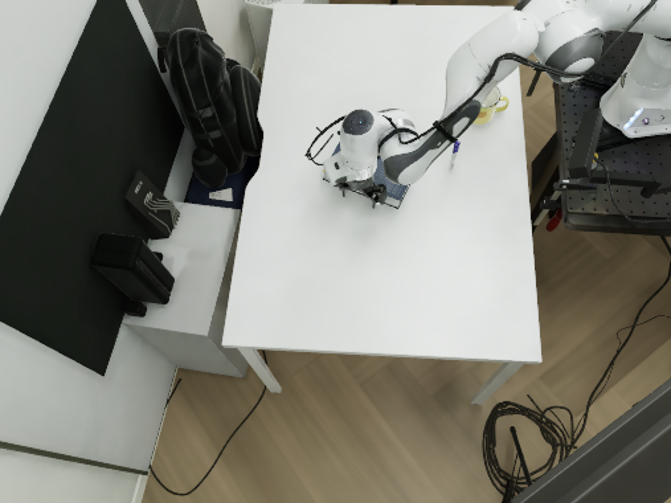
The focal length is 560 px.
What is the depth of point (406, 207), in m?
1.561
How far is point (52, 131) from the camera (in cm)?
122.2
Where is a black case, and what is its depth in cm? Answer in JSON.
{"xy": [147, 272], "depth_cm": 148.3}
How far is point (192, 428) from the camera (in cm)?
205.8
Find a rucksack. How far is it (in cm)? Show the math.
Position in the image: (228, 95)
Opposite edges: (202, 30), (238, 171)
Size in pixels = sqrt((238 - 202)^2 + (171 - 30)^2) = 146 px
Actual size: about 43.5 cm
Depth = focal length * actual size / size in pixels = 560 * 43.5 / 146 = 166.8 cm
